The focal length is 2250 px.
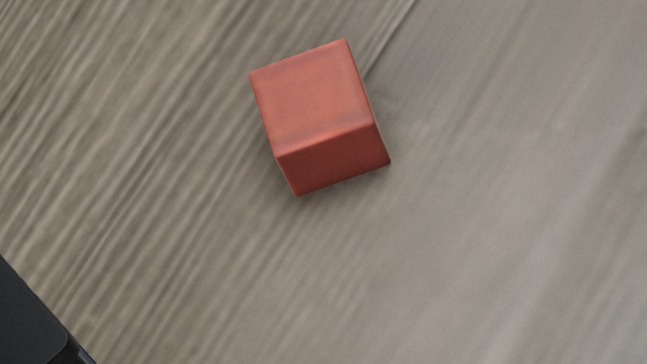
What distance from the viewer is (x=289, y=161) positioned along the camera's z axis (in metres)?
0.630

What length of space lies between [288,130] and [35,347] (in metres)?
0.249

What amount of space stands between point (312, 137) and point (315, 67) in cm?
2.1

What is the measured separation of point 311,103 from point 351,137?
0.048ft

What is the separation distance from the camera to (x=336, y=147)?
631 millimetres

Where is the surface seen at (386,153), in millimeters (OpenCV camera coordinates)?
(18, -8, 645)

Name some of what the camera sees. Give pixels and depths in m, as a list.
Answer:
- red cube [312, 120]: 0.628 m

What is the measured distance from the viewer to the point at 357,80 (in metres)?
0.631

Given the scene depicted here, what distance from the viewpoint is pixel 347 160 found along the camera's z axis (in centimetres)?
64.0

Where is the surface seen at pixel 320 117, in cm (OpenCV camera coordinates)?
(-0.1, -1.8, 62.8)

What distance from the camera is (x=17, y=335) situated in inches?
15.26

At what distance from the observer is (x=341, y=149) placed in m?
0.633

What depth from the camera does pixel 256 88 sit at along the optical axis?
2.086ft

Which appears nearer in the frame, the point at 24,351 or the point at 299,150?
the point at 24,351

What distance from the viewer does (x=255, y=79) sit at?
2.089 feet

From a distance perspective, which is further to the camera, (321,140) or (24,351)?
(321,140)

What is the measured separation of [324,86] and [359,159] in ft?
0.082
